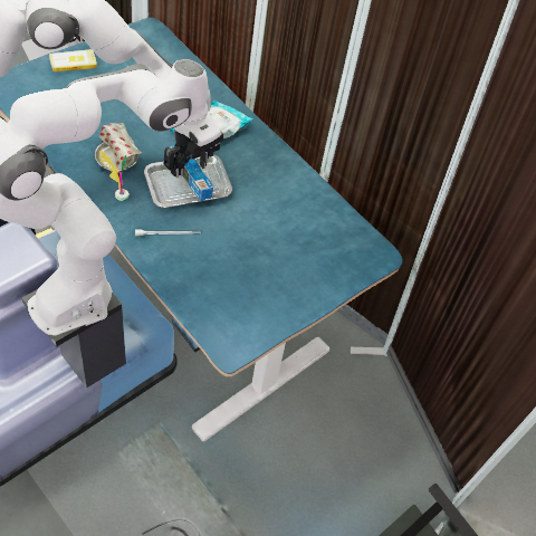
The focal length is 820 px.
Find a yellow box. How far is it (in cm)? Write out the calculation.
Pixel: (86, 63)
Endpoints: (50, 62), (95, 58)
Apparent span = √((95 - 50)² + (62 - 58)²) = 45 px
Real span ≈ 15.2 cm
Distance from the camera = focal length · real span / apparent span = 820 · 15.2 / 45 = 277.0 cm
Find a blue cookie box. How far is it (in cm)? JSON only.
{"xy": [191, 171], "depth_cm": 249.3}
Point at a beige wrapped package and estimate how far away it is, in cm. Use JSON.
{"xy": [117, 137], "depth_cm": 254.7}
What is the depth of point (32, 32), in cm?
197.1
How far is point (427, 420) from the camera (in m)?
2.89
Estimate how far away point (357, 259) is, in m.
2.45
